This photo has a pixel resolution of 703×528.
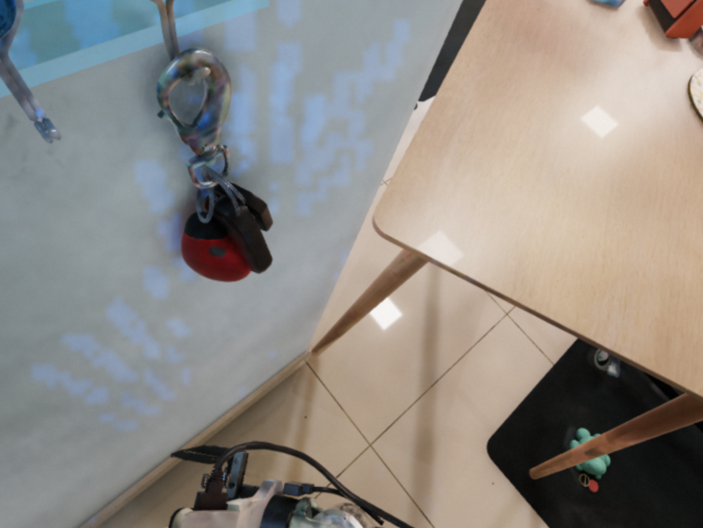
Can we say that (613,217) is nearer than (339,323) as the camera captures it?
Yes

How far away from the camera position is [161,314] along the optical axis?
0.281 metres

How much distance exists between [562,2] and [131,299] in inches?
32.57

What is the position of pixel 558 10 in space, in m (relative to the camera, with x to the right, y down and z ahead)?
(0.348, -0.427, 0.690)

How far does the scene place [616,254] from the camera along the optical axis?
1.622ft

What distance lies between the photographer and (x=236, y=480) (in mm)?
358

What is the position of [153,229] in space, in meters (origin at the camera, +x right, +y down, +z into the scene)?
(-0.099, -0.017, 0.198)

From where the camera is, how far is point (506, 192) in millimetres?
501

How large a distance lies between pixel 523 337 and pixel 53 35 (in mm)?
1366

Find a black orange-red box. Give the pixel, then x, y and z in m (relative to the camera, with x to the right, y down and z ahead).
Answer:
(680,10), at (0.542, -0.417, 0.677)

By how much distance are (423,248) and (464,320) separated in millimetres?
889

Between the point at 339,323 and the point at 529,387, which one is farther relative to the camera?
the point at 529,387

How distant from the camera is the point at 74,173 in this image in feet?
0.466

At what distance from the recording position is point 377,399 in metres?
1.114

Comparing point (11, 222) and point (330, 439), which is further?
point (330, 439)

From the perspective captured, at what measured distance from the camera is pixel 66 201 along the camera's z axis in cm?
14.9

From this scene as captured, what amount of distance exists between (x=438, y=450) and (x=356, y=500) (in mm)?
822

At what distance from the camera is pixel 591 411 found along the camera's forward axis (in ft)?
4.006
